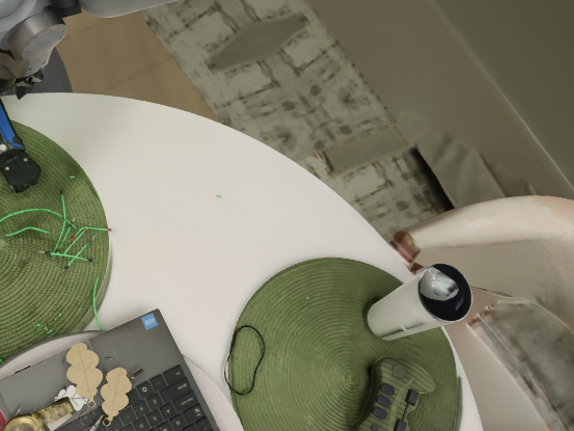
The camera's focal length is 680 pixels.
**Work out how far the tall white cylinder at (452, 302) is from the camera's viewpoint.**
987 mm

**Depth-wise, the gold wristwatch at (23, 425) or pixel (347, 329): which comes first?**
the gold wristwatch at (23, 425)

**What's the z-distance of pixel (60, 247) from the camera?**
922 mm

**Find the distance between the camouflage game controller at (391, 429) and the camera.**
967 mm

